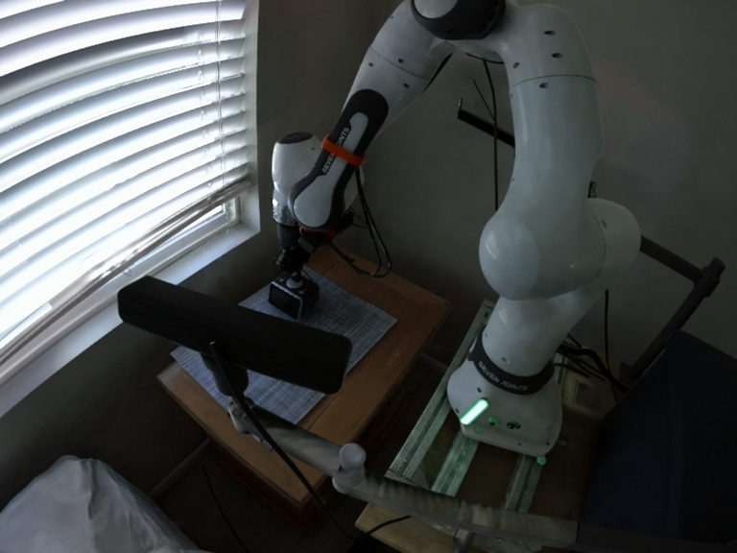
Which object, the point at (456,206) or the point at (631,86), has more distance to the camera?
point at (456,206)

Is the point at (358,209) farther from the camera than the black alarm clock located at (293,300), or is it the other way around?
point at (358,209)

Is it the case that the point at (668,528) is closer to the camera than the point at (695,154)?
Yep

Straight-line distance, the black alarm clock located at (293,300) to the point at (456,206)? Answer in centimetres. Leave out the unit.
60.1

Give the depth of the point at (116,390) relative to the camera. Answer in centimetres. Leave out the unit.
73.5

